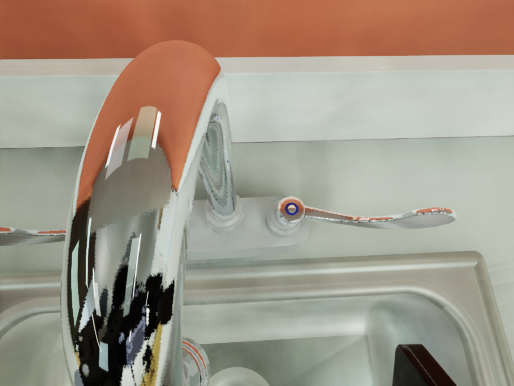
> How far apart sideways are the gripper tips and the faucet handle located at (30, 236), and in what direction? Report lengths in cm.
Estimate: 14.8cm to the left.
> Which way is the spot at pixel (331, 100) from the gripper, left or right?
That's right.
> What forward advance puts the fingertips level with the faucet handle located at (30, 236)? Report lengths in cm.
Looks like 10.1cm.
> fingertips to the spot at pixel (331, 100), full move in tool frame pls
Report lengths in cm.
Shift 6.0cm to the right, 10.1cm up and 17.8cm forward.
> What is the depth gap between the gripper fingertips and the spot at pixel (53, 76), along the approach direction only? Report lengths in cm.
About 13.6cm along the axis.
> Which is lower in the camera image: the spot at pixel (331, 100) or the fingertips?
In the camera image, the fingertips appear lower than the spot at pixel (331, 100).
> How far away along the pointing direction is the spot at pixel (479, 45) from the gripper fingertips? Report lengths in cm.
Looks like 15.2cm.
